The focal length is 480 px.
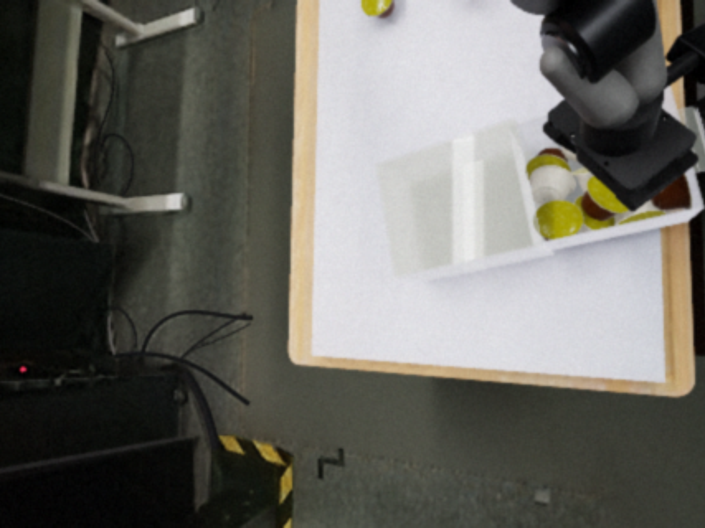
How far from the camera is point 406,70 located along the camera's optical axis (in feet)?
2.46

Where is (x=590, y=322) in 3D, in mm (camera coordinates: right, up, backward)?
(301, -74, -598)

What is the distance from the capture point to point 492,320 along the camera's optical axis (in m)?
0.66

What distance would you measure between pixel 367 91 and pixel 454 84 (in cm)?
14.7

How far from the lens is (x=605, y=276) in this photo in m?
0.59

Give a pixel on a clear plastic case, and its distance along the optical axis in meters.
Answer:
(466, 193), 0.577 meters

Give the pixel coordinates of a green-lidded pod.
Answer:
[550, 155]

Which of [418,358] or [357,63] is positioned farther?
[357,63]

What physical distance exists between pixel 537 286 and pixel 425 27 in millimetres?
431

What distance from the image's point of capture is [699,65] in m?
0.37

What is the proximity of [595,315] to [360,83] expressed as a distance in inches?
19.81

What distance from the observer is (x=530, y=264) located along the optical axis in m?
0.64

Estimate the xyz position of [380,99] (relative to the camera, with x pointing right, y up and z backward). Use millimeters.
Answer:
(45, 262, -769)

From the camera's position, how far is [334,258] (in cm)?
79.0

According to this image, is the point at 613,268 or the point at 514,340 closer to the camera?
the point at 613,268

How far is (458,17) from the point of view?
2.346ft

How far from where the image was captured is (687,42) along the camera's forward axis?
371 millimetres

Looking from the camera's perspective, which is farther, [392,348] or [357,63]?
[357,63]

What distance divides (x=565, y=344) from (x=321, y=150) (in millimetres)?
486
